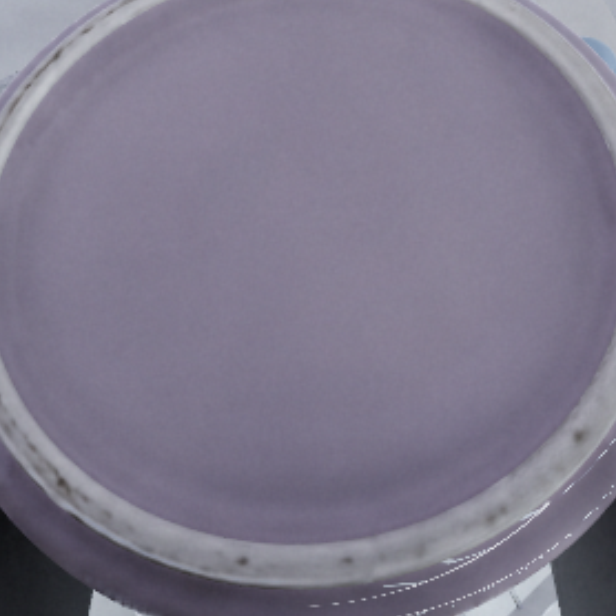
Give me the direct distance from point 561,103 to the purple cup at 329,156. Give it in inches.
1.3
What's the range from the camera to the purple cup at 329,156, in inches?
3.7
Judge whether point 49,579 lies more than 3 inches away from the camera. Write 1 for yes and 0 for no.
1
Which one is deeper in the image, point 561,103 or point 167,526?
point 561,103
